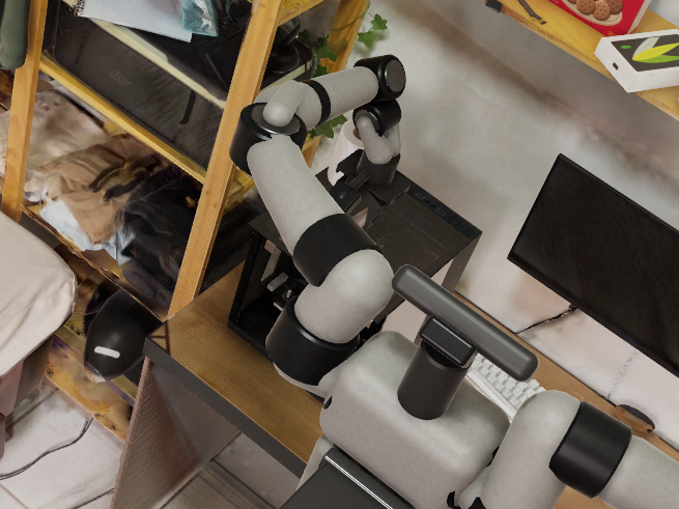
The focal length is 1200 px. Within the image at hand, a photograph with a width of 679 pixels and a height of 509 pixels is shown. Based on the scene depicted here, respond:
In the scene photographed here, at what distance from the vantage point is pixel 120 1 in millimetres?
2132

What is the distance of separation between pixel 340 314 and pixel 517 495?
27.4 cm

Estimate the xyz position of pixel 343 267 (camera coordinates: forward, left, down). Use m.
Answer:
(1.328, -0.005, 0.015)

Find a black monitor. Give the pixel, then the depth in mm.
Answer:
(581, 211), 1903 mm

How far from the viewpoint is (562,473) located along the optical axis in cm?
126.2

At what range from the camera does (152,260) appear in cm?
233.5

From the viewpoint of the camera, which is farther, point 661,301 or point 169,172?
point 169,172

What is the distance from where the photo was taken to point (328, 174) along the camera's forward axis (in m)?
2.020

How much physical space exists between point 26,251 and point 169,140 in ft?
1.435

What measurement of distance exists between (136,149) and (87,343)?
418 mm

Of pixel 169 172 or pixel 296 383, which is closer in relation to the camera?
pixel 296 383

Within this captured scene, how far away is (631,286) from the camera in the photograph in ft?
6.341

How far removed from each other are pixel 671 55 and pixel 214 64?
2.599ft

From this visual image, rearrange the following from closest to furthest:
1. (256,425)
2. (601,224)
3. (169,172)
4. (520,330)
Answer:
(601,224), (256,425), (520,330), (169,172)

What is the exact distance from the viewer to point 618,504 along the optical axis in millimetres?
1258

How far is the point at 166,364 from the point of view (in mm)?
2079

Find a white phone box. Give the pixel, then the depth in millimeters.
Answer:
(650,67), 1674 millimeters

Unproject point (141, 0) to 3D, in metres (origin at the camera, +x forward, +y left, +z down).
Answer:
(2.151, 0.355, -0.455)

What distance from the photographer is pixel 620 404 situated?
222.5cm
